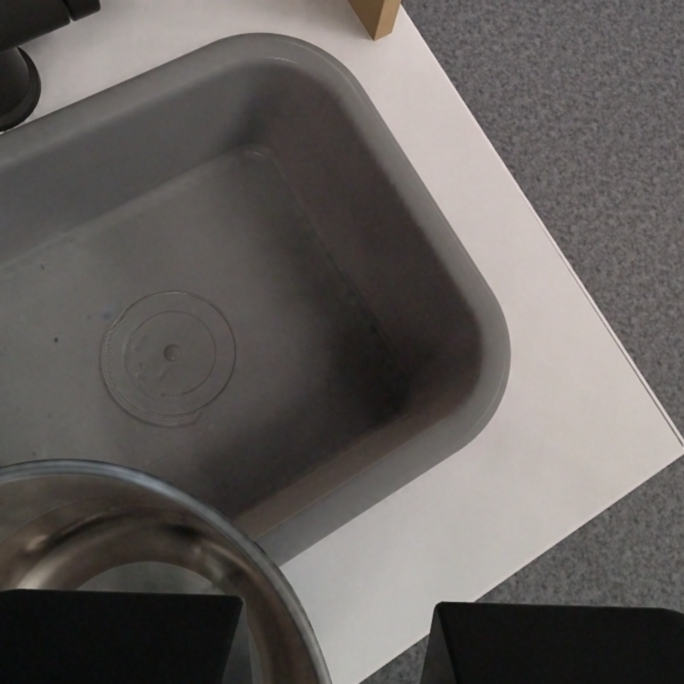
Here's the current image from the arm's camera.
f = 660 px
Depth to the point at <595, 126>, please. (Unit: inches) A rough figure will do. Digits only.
40
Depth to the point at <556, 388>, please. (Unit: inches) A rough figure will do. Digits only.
10
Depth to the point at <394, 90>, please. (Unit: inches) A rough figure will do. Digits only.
10
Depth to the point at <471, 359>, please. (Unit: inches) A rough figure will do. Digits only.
10
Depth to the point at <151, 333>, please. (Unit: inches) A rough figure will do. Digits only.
12
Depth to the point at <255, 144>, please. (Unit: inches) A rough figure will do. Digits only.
13
